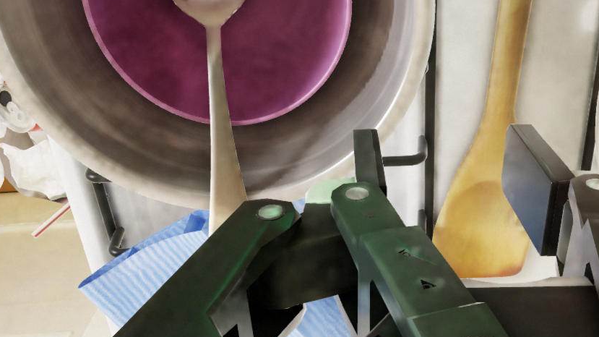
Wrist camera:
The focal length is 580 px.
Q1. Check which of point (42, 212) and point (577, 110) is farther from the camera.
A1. Comparing point (42, 212) with point (577, 110), the object at greater depth is point (42, 212).

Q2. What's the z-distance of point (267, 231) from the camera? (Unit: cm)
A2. Point (267, 231) has a depth from the camera of 11.5 centimeters.

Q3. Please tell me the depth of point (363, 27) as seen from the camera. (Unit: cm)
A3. In this image, the depth of point (363, 27) is roughly 29.7 centimeters.

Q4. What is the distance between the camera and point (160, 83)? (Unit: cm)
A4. In this image, the depth of point (160, 83) is roughly 29.9 centimeters.

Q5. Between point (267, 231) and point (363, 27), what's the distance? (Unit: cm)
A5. Going straight from point (267, 231) to point (363, 27) covers 20.5 centimeters.

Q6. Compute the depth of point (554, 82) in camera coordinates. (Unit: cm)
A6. The camera's distance to point (554, 82) comes out to 35.4 centimeters.

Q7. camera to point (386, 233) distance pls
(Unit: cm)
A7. Point (386, 233) lies at roughly 10.3 centimeters from the camera.

